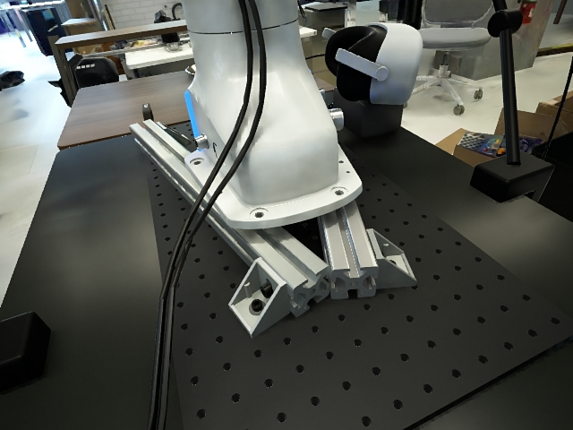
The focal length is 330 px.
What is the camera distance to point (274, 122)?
287mm

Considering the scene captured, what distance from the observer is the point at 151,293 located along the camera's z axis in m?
0.34

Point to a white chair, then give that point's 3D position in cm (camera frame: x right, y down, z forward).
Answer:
[441,36], at (106.3, -122.2, 225.0)

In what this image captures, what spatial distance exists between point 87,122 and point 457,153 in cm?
139.5

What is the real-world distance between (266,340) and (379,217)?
19.6cm

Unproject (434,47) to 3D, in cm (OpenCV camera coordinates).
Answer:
(97.0, -109.9, 215.3)

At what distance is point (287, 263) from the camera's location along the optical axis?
0.924ft

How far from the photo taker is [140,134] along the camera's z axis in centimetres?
52.5

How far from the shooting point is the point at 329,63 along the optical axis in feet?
1.93

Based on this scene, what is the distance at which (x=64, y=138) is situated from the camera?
681 mm

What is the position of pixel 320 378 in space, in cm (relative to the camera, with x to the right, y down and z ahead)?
(2.5, 12.1, 24.4)

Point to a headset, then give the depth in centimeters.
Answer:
(382, 68), 45.2 centimeters

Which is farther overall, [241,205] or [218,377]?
[241,205]

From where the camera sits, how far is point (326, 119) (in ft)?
1.00

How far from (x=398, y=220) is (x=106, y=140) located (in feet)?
1.90

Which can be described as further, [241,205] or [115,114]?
[115,114]

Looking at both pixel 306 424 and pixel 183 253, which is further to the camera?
pixel 183 253

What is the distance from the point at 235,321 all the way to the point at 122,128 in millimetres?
583

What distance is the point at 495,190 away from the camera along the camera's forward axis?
40.3 cm
